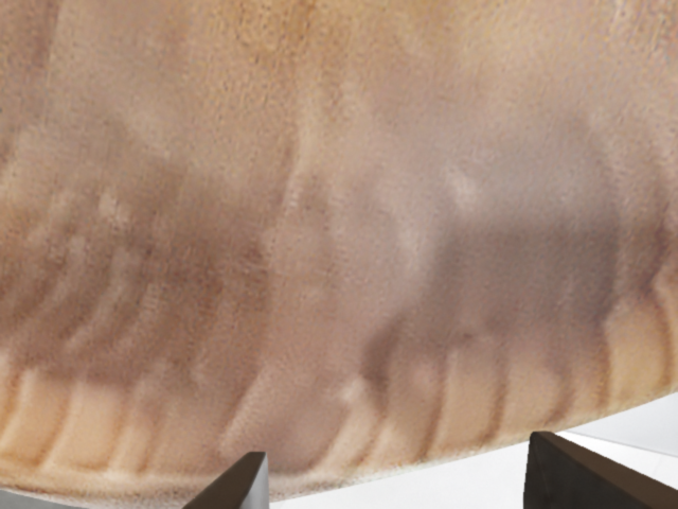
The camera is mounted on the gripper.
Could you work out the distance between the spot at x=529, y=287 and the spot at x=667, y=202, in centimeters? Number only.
3.0

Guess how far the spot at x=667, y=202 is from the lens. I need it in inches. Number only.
4.6

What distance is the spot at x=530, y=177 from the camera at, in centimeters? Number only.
11.5

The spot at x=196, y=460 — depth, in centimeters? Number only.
13.6

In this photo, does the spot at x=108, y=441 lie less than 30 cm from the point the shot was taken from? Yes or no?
Yes.

